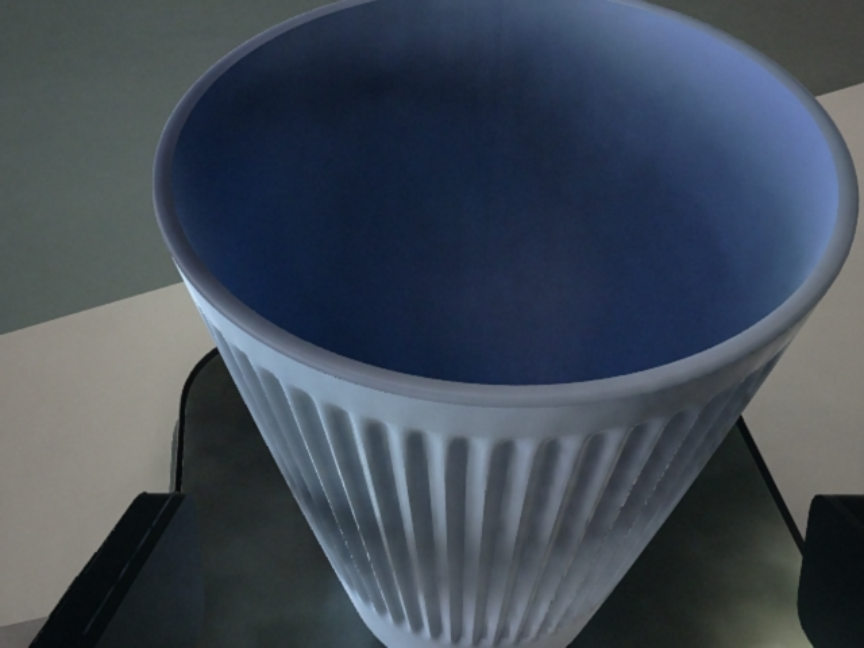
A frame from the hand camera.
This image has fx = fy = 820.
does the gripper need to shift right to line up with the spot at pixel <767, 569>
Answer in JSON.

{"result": true}

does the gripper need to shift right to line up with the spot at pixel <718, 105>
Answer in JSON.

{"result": true}

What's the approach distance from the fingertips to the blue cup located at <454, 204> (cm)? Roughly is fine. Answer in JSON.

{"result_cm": 4}

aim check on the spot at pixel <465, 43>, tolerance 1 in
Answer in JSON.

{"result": false}

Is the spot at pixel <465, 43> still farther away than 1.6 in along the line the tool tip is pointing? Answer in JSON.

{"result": false}

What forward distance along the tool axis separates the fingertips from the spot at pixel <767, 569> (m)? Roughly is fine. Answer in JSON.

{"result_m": 0.04}

